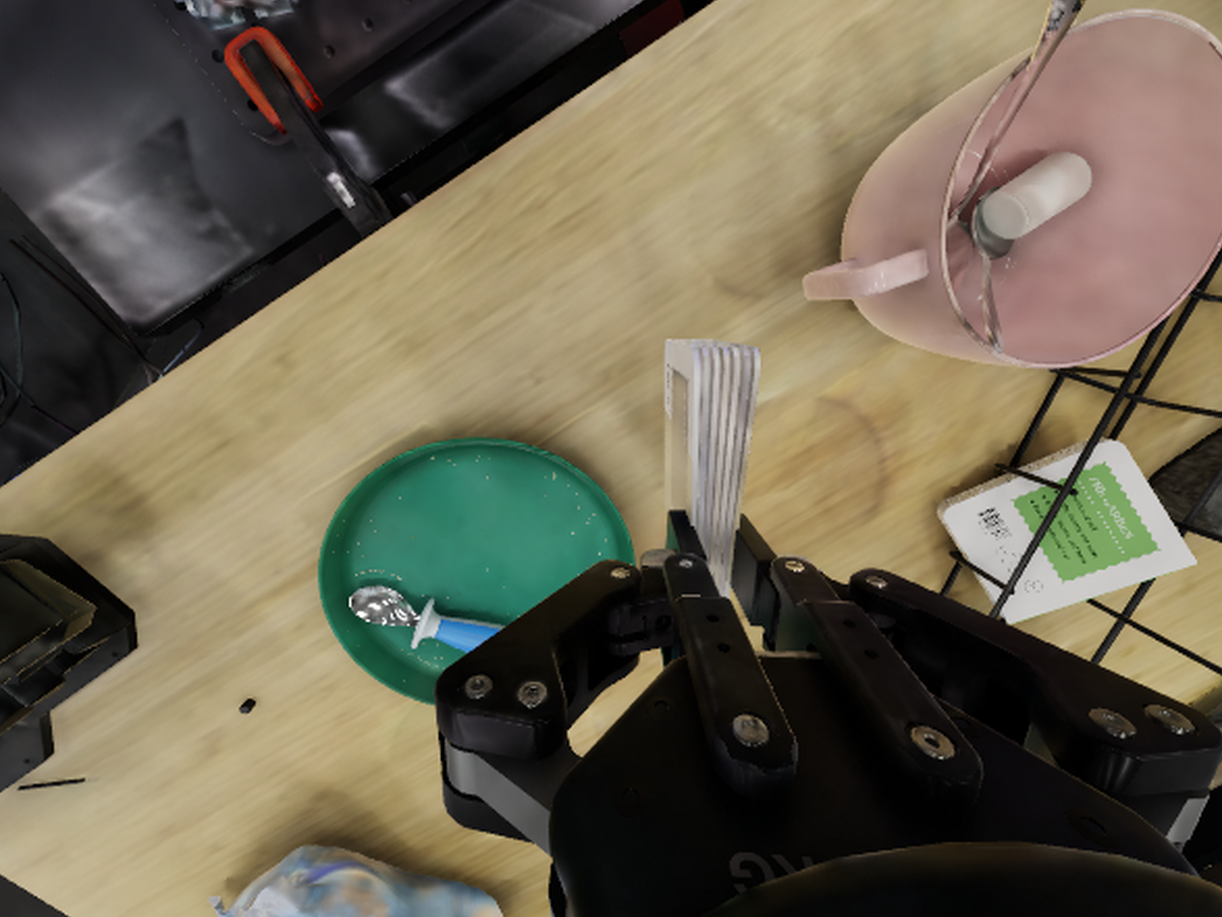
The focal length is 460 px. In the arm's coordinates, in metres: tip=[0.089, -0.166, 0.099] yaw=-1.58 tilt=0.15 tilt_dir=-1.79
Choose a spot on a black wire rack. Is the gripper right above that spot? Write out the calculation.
Black wire rack: pixel (1162, 352)
Spot straight below the gripper: (699, 528)
Offset right in the picture ≈ 0.332 m
Offset up in the picture ≈ 0.060 m
Picture right, in the arm's axes = (cos(yaw), sin(yaw)) = (cos(-1.58), sin(-1.58)) = (-0.009, -1.000)
Picture up, in the arm's axes = (-sin(yaw), cos(yaw)) = (1.000, -0.009)
Move = offset right * picture right + offset up * picture up = 0.332 * (-0.009, -1.000) + 0.060 * (1.000, -0.009) = (0.057, -0.333) m
Goal = tip + move = (0.089, -0.166) + (0.057, -0.333) = (0.146, -0.499) m
Distance to move = sqrt(0.057^2 + (-0.333)^2) = 0.338 m
Lined up (within 0.02 m)? 0.338 >= 0.02, so no
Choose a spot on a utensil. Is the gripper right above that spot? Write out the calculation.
Utensil: pixel (959, 236)
Spot straight below the gripper: (699, 528)
Offset right in the picture ≈ 0.158 m
Offset up in the picture ≈ 0.120 m
Picture right, in the arm's axes = (cos(yaw), sin(yaw)) = (cos(-1.58), sin(-1.58)) = (-0.009, -1.000)
Picture up, in the arm's axes = (-sin(yaw), cos(yaw)) = (1.000, -0.009)
Move = offset right * picture right + offset up * picture up = 0.158 * (-0.009, -1.000) + 0.120 * (1.000, -0.009) = (0.119, -0.159) m
Goal = tip + move = (0.089, -0.166) + (0.119, -0.159) = (0.208, -0.325) m
Distance to move = sqrt(0.119^2 + (-0.159)^2) = 0.199 m
Lined up (within 0.02 m)? 0.199 >= 0.02, so no
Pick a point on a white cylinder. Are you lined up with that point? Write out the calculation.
White cylinder: pixel (1004, 204)
Spot straight below the gripper: (699, 528)
Offset right in the picture ≈ 0.170 m
Offset up in the picture ≈ 0.134 m
Picture right, in the arm's axes = (cos(yaw), sin(yaw)) = (cos(-1.58), sin(-1.58)) = (-0.009, -1.000)
Picture up, in the arm's axes = (-sin(yaw), cos(yaw)) = (1.000, -0.009)
Move = offset right * picture right + offset up * picture up = 0.170 * (-0.009, -1.000) + 0.134 * (1.000, -0.009) = (0.132, -0.171) m
Goal = tip + move = (0.089, -0.166) + (0.132, -0.171) = (0.221, -0.337) m
Distance to move = sqrt(0.132^2 + (-0.171)^2) = 0.216 m
Lined up (within 0.02 m)? 0.216 >= 0.02, so no
